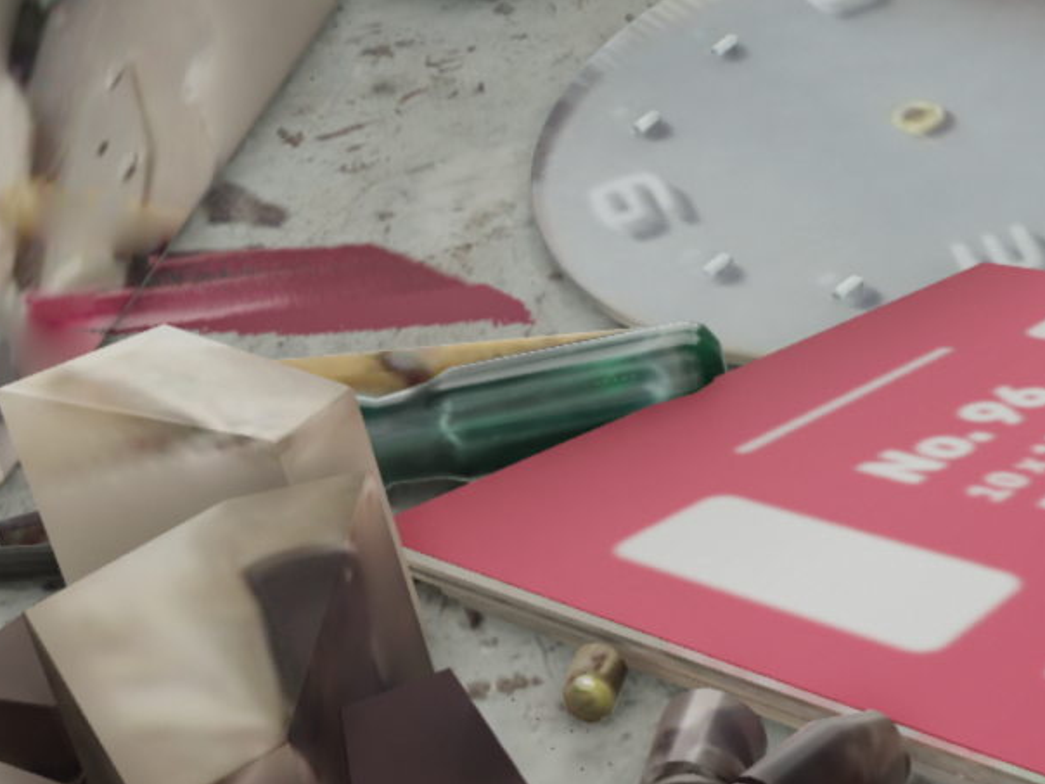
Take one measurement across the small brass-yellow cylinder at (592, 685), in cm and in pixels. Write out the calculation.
True size ≈ 1.7 cm
Edges: (579, 719), (609, 645)
Size in the image = √((609 - 579)² + (719 - 645)²) = 80 px
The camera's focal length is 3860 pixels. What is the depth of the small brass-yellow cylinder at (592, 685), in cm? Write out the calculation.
Depth = focal length × true size / size in the image = 3860 × 1.7 / 80 = 82.0 cm
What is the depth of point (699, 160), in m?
0.95
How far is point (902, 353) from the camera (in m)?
0.84
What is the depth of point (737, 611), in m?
0.80
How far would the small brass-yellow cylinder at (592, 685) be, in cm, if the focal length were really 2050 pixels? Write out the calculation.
Depth = focal length × true size / size in the image = 2050 × 1.7 / 80 = 43.6 cm
